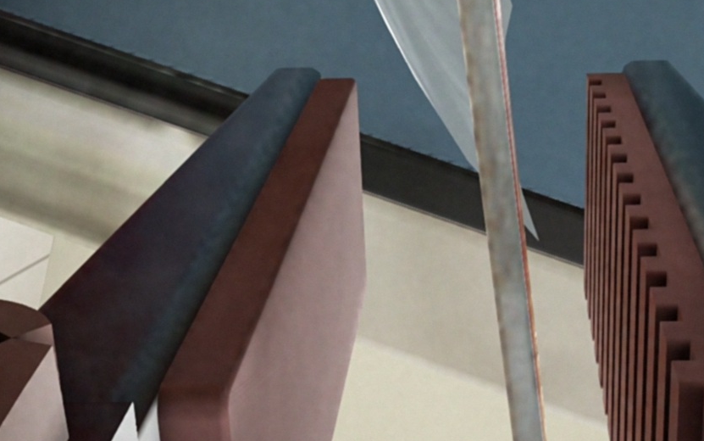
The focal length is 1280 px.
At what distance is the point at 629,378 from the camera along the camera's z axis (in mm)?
73

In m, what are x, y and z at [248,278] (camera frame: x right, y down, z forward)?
(-0.005, 0.003, 0.066)

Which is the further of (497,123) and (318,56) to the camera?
(318,56)

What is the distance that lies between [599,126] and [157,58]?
27.4 centimetres

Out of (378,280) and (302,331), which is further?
(378,280)

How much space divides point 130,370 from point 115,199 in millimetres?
316

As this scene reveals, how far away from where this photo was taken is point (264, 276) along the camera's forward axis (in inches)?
2.59

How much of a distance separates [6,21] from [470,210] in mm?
139

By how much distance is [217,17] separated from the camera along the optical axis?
0.35 m

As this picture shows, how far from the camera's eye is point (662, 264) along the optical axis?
0.212 feet

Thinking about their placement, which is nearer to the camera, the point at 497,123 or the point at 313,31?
the point at 497,123

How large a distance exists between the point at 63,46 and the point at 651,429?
314 mm

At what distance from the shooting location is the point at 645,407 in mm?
66

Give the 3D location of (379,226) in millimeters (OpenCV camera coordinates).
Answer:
(7, 2, 351)

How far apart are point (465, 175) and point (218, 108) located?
0.07m

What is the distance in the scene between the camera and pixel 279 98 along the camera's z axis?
3.81 inches

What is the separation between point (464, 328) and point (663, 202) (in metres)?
0.28

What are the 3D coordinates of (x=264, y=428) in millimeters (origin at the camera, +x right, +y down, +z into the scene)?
(-4, 10, 63)

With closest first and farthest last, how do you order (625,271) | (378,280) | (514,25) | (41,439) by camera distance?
(41,439) → (625,271) → (514,25) → (378,280)

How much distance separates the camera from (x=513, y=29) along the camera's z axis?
33.2 cm

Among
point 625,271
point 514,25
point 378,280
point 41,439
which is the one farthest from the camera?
point 378,280

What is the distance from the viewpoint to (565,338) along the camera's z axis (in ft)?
1.14

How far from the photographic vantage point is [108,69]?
355 mm
